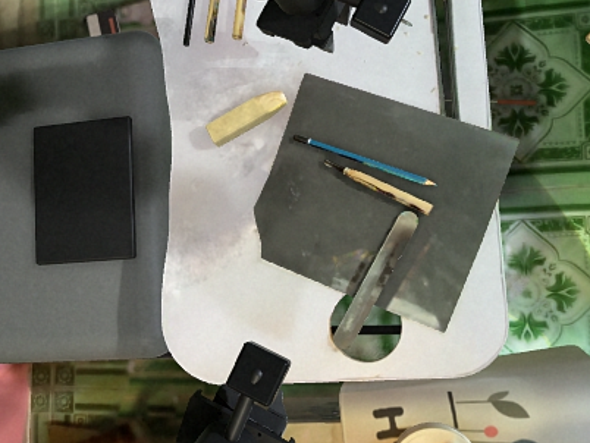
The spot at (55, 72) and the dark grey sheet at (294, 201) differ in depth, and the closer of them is the dark grey sheet at (294, 201).
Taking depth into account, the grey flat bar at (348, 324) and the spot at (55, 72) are 22 in apart.
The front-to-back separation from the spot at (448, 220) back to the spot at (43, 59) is 6 in.
